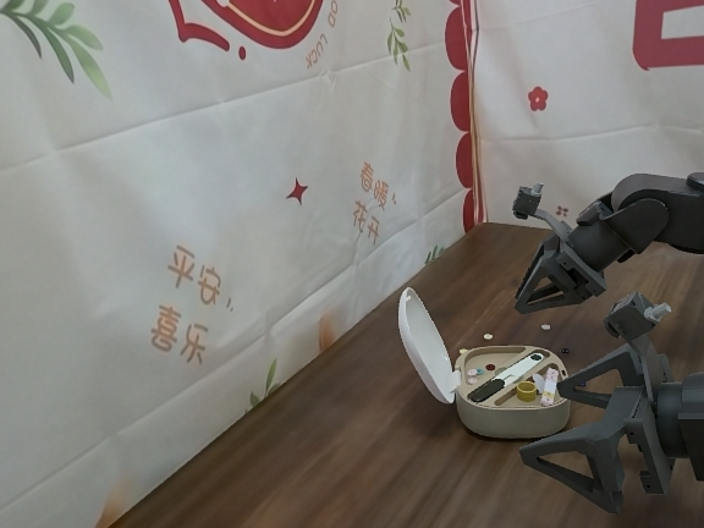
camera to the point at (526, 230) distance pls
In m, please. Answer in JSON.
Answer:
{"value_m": 1.132}
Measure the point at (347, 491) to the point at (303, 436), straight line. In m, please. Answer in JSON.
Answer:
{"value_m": 0.098}
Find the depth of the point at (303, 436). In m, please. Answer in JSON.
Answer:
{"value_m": 0.662}
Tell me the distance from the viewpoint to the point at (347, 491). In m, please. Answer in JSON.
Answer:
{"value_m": 0.582}
